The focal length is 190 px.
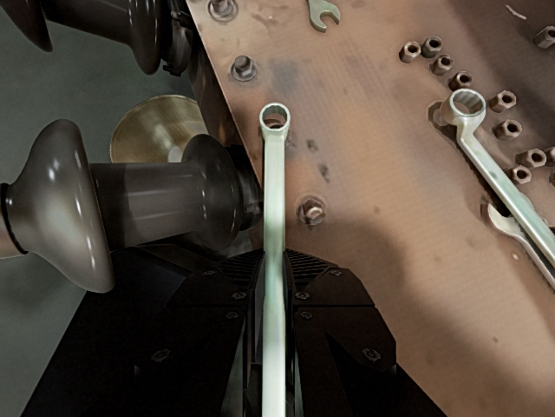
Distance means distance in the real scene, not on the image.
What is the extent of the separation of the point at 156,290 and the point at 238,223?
453 mm

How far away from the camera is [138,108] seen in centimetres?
54.8

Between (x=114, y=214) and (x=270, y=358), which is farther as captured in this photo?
(x=114, y=214)

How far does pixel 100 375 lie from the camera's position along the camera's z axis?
1.508 ft

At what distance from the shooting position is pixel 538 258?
144 millimetres

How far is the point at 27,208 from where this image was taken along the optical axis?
111 millimetres

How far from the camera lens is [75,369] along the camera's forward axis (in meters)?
0.462

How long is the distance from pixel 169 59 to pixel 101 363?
67.5 cm

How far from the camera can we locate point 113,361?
464 mm

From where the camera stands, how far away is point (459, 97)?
0.511 feet

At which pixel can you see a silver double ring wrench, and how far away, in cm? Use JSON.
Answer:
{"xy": [492, 169], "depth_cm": 15.1}

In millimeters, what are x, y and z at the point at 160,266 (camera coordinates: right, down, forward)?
(-304, 150, 499)

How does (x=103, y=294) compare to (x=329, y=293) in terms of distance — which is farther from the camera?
(x=103, y=294)

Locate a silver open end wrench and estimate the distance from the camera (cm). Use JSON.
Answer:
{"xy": [516, 228], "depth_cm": 14.7}

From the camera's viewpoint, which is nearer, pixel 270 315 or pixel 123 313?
pixel 270 315

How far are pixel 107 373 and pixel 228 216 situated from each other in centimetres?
60.3

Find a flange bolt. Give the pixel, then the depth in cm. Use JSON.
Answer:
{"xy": [244, 68], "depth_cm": 16.5}

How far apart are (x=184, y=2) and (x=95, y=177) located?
256 mm

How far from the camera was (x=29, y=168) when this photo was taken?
111 mm

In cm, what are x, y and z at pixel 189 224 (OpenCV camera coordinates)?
(-8.4, 1.5, 18.2)

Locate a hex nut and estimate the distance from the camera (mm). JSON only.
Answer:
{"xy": [464, 81], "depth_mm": 168}

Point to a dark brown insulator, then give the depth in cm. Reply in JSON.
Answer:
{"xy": [74, 233], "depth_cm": 10.5}
